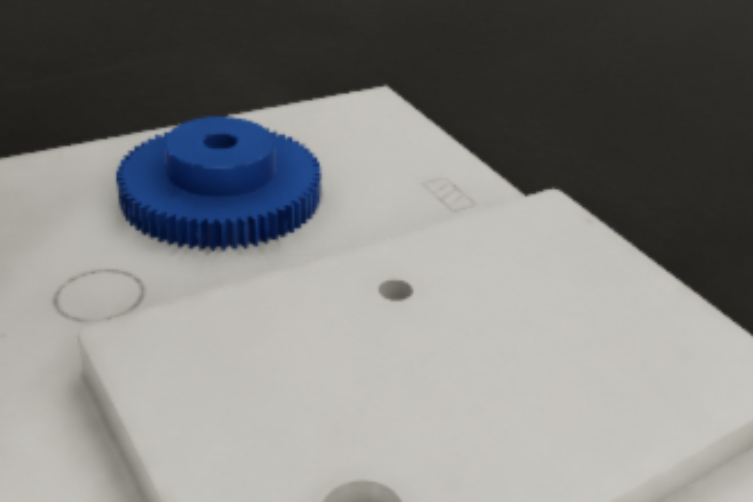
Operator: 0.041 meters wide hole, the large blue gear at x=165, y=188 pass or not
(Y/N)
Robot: N
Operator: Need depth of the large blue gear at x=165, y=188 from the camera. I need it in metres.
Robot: 0.277 meters
